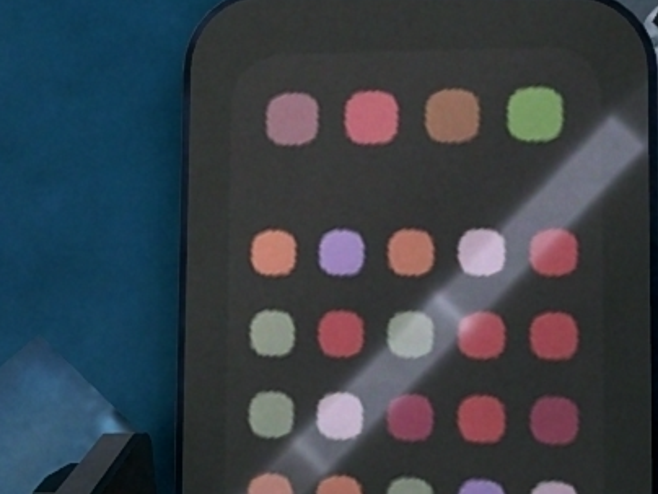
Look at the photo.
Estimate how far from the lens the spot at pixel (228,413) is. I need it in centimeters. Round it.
about 15 cm
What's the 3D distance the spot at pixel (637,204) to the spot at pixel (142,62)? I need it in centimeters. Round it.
about 10 cm
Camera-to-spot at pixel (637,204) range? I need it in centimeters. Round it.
about 14 cm
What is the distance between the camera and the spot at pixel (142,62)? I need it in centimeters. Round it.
about 17 cm
